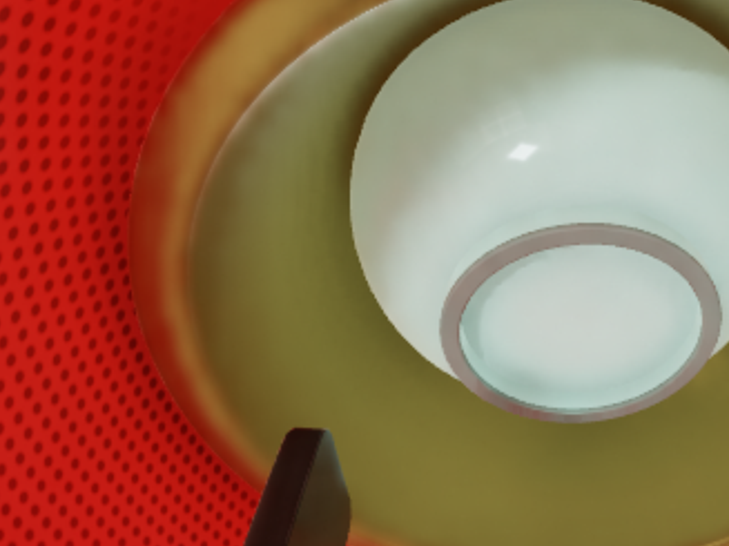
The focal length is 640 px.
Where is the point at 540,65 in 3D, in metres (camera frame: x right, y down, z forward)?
(0.035, -0.043, 0.122)

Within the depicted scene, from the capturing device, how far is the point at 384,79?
166 mm

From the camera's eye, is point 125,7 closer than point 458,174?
Yes

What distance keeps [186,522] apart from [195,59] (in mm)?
122

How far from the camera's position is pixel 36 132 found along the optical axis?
101 millimetres

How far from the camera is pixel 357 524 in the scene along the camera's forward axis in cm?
17.5

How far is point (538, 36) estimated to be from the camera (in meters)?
0.12

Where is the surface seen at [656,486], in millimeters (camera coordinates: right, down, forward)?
(90, 71, 181)

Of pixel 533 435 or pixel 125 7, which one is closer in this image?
pixel 125 7

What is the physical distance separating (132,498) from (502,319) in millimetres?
102

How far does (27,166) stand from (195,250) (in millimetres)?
39

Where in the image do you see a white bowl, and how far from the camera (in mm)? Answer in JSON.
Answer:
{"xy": [634, 241], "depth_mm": 114}

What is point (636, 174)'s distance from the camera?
0.12m

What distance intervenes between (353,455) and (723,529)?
4.46 inches

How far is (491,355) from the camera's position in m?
0.15

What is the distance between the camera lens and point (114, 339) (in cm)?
14.2

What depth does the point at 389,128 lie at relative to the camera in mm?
145
